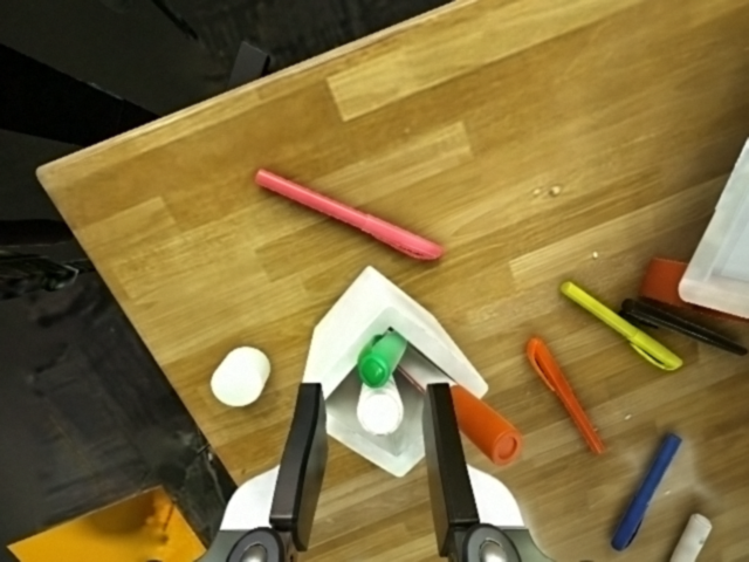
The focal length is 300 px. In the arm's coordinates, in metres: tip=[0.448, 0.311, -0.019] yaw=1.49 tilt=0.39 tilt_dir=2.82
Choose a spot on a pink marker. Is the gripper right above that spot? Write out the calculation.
Pink marker: pixel (337, 212)
Spot straight below the gripper: (369, 379)
Error right in the picture: about -0.012 m
Error up in the picture: about 0.060 m
Picture right, in the arm's axes = (cos(yaw), sin(yaw)) = (cos(1.49), sin(1.49)) = (0.081, 0.997)
Picture up, in the arm's axes = (-sin(yaw), cos(yaw)) = (-0.997, 0.081)
Move = error right * picture right + error up * picture up = -0.012 * (0.081, 0.997) + 0.060 * (-0.997, 0.081) = (-0.061, -0.007) m
Goal = tip + move = (0.448, 0.311) + (-0.061, -0.007) = (0.387, 0.304) m
Distance to move = sqrt((-0.061)^2 + (-0.007)^2) = 0.061 m
Lined up (within 0.02 m)? 0.061 >= 0.02, so no
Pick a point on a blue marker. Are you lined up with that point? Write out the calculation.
Blue marker: pixel (648, 485)
Spot straight below the gripper: (369, 379)
Error right in the picture: about 0.281 m
Error up in the picture: about -0.198 m
Picture right, in the arm's axes = (cos(yaw), sin(yaw)) = (cos(1.49), sin(1.49)) = (0.081, 0.997)
Picture up, in the arm's axes = (-sin(yaw), cos(yaw)) = (-0.997, 0.081)
Move = error right * picture right + error up * picture up = 0.281 * (0.081, 0.997) + (-0.198) * (-0.997, 0.081) = (0.220, 0.264) m
Goal = tip + move = (0.448, 0.311) + (0.220, 0.264) = (0.668, 0.575) m
Distance to move = sqrt(0.220^2 + 0.264^2) = 0.344 m
Lined up (within 0.02 m)? 0.344 >= 0.02, so no
